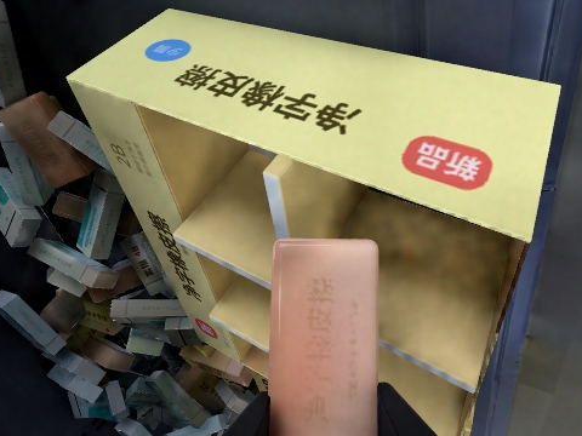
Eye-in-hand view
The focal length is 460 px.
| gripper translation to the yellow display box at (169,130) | Left by 5.4 centimeters, up by 5.4 centimeters, forward by 7.9 centimeters. |
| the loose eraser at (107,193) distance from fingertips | 22.9 centimeters. |
